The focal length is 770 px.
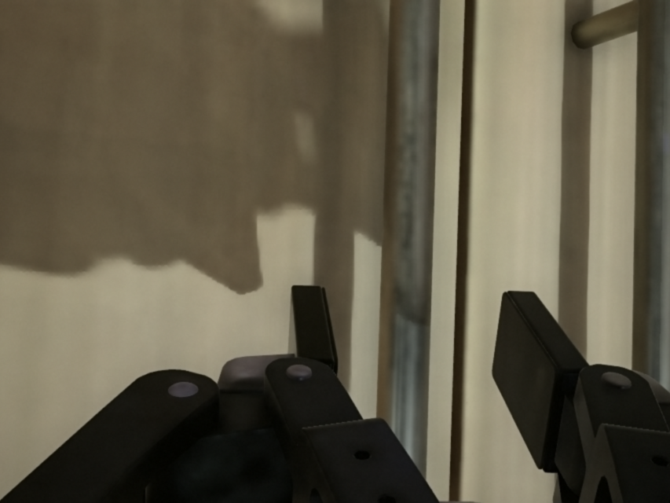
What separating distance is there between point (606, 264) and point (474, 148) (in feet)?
0.207

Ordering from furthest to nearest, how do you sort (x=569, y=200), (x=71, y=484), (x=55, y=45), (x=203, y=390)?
1. (x=569, y=200)
2. (x=55, y=45)
3. (x=203, y=390)
4. (x=71, y=484)

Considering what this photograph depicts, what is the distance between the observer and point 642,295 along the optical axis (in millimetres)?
217

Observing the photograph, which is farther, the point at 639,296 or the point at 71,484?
the point at 639,296

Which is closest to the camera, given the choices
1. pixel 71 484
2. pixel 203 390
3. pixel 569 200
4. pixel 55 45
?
pixel 71 484

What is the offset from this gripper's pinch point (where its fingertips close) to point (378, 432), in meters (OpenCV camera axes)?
(-0.011, 0.007, -0.073)

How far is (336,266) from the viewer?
0.207 m

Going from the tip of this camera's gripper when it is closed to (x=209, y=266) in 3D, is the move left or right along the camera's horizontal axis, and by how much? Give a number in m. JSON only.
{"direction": "left", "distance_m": 0.048}

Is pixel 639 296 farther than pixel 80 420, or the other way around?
pixel 639 296

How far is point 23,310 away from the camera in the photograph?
0.170 metres

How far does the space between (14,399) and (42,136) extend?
2.31 inches

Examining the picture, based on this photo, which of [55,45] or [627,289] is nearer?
[55,45]

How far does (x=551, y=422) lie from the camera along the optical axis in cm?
14.0

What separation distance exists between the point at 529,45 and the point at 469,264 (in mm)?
72

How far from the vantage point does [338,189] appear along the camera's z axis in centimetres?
20.8

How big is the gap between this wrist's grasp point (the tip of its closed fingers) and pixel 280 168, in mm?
56

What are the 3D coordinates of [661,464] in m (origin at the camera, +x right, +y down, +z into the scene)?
(0.042, 0.027, 0.101)

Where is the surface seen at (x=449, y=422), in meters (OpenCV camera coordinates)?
(0.033, 0.049, 0.223)

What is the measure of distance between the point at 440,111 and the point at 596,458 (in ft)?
0.440

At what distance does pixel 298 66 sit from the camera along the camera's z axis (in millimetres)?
203

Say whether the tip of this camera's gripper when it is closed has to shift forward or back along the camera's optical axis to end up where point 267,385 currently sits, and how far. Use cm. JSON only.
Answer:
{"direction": "back", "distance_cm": 5.3}

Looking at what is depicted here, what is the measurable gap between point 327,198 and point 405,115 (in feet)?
0.124

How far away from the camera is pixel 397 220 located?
0.177 metres

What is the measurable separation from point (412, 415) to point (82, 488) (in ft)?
0.312

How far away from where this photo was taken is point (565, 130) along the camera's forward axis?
24.6 cm

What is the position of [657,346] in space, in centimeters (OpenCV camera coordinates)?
(8.8, 2.6, 21.4)

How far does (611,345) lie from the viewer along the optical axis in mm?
253
